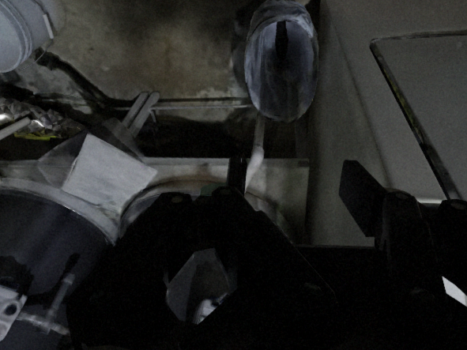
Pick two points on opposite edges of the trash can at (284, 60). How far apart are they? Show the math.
Real size ≈ 18.8 cm
Opposite edges: (244, 60), (319, 60)
Apparent size = 319 - 244 = 75 px
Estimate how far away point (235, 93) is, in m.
1.191
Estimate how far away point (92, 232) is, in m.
1.079
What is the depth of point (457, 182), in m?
0.308
